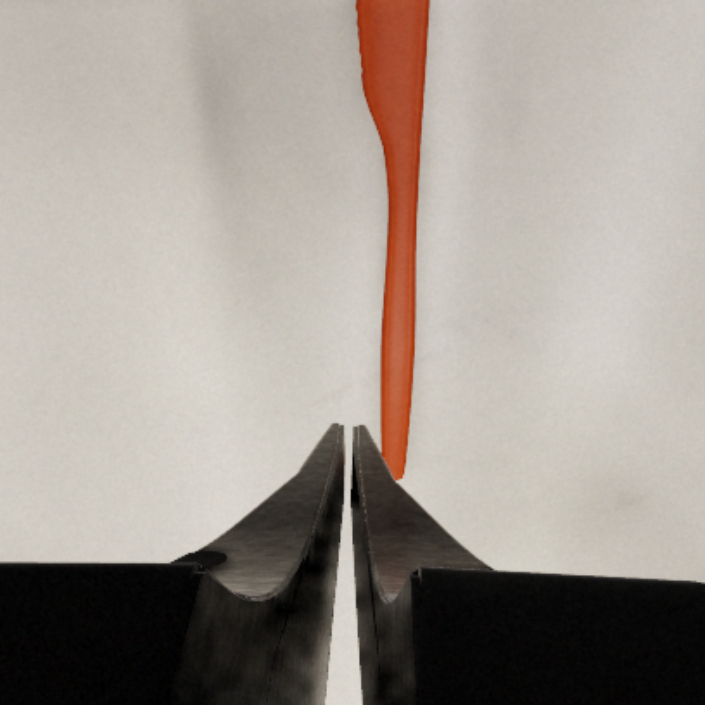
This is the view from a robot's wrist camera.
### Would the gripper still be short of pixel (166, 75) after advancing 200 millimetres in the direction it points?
Nope.

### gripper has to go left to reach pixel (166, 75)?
Yep.

